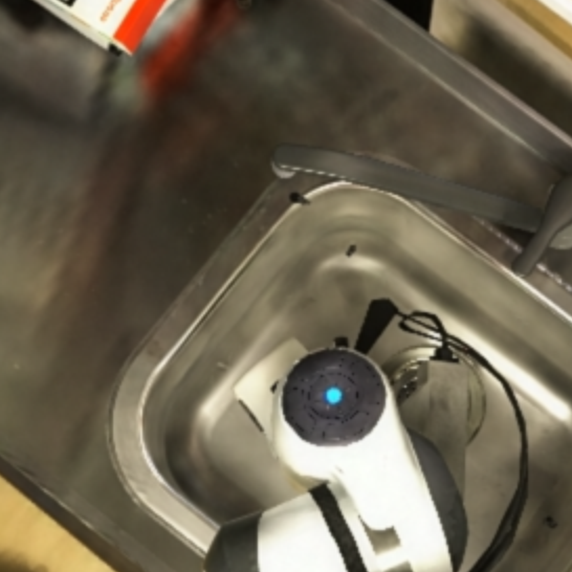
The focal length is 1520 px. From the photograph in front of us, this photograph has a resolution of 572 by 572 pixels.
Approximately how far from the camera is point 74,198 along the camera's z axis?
144.2cm

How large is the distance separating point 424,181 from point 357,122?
0.457 ft

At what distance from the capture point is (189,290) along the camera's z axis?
141.5 cm

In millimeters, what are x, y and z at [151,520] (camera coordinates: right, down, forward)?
(-122, 213, 1371)

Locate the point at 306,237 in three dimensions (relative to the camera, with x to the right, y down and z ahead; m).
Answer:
(0.021, -0.048, 1.526)

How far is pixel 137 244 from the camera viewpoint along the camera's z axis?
1.43 m

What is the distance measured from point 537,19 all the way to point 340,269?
316mm

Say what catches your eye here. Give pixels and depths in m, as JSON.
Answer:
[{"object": "tap lever", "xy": [564, 204], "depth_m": 1.313}, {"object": "faucet", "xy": [281, 166], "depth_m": 1.296}]

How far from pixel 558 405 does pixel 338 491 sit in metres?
0.56

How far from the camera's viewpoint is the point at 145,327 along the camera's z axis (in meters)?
1.41

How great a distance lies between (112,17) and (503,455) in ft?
1.87

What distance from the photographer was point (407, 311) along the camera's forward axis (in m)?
1.55

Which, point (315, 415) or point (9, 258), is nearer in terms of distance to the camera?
point (315, 415)

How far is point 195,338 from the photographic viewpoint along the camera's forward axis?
1.43 meters

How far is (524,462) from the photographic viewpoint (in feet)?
3.43

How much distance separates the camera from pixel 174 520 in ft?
4.49

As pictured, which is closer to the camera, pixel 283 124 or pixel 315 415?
pixel 315 415
